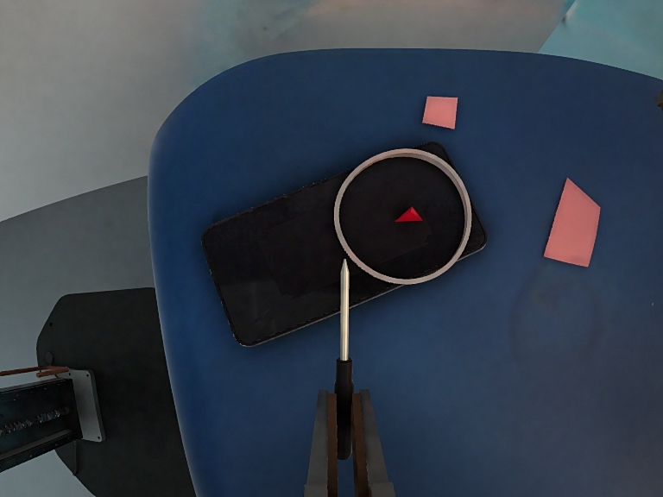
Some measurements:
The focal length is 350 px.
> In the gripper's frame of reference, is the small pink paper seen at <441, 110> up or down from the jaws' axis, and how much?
122 millimeters up
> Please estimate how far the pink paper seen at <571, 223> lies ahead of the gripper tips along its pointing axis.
103 millimeters
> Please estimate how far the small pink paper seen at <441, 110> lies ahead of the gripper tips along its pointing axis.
137 millimeters
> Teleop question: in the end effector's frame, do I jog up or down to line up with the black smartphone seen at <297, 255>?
up
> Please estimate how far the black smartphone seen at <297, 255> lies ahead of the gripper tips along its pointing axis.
84 millimeters
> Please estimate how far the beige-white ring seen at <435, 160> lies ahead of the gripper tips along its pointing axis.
107 millimeters
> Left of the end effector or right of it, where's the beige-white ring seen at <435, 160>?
right
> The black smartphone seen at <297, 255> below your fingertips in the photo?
no
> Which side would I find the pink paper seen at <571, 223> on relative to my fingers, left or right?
right
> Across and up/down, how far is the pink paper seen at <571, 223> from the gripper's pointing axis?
171 millimeters to the right and 51 millimeters up
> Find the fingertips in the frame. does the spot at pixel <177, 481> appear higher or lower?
lower
